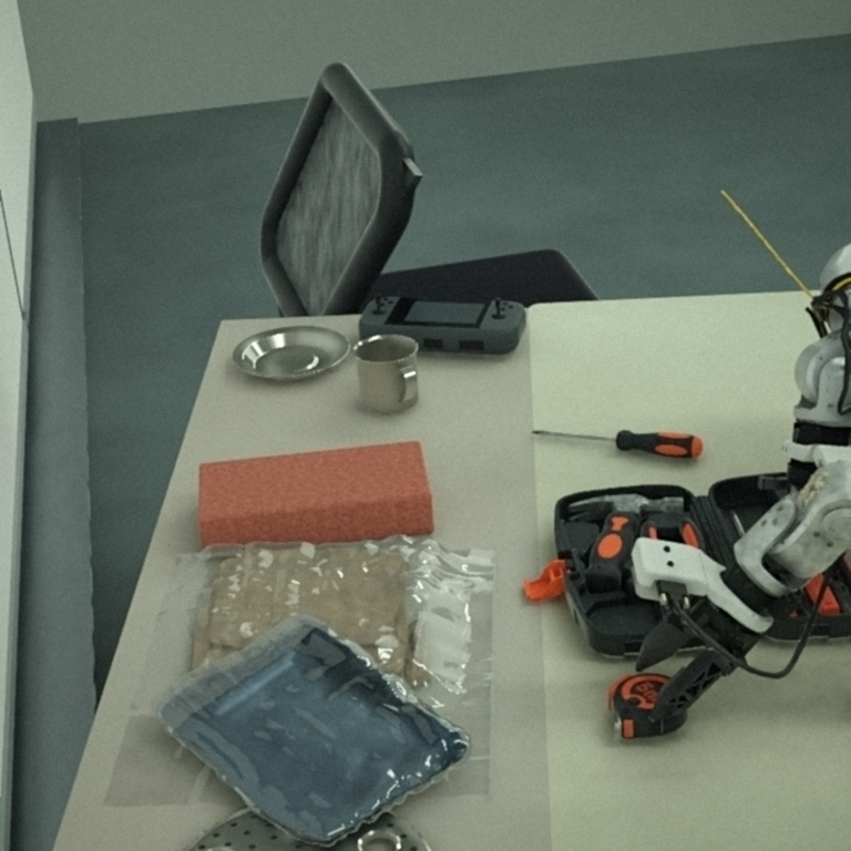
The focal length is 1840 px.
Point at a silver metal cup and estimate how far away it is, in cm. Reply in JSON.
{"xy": [385, 377], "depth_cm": 198.3}
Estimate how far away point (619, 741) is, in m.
1.471
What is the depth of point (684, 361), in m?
2.073
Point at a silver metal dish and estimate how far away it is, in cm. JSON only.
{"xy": [287, 342], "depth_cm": 217.7}
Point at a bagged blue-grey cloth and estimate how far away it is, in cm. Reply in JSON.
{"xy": [284, 723], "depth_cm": 146.3}
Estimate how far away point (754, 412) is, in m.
1.953
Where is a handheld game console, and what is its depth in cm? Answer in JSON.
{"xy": [504, 323], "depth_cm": 211.0}
